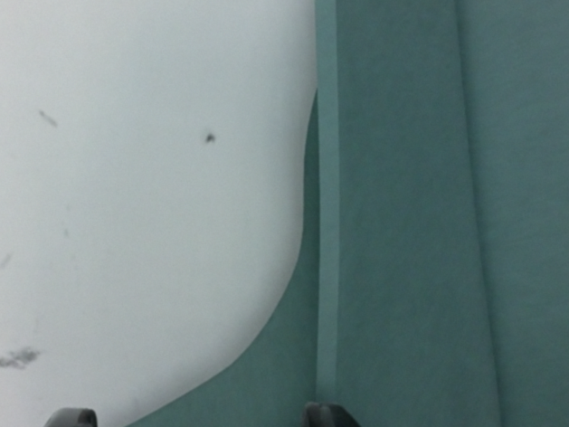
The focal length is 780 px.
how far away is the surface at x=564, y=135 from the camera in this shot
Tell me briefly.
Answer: The depth of the surface at x=564, y=135 is 16.8 cm.
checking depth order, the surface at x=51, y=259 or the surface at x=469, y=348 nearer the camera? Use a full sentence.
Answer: Comparing the surface at x=51, y=259 with the surface at x=469, y=348, the nearer to the camera is the surface at x=469, y=348.
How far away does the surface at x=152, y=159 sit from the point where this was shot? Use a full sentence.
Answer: Seen from the camera, the surface at x=152, y=159 lies at a depth of 22.0 cm.
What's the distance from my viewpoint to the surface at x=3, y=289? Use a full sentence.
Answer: Seen from the camera, the surface at x=3, y=289 lies at a depth of 24.9 cm.
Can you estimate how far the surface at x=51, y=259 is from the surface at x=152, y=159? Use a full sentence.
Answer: As the crow flies, the surface at x=152, y=159 to the surface at x=51, y=259 is 5.1 cm.
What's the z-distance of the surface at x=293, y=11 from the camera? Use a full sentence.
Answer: The surface at x=293, y=11 lies at roughly 19.6 cm from the camera.
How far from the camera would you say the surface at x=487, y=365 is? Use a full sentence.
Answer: From where the picture was taken, the surface at x=487, y=365 is about 18.2 cm away.
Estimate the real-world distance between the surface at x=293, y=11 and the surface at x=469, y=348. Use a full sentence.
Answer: The surface at x=293, y=11 and the surface at x=469, y=348 are 9.1 cm apart.
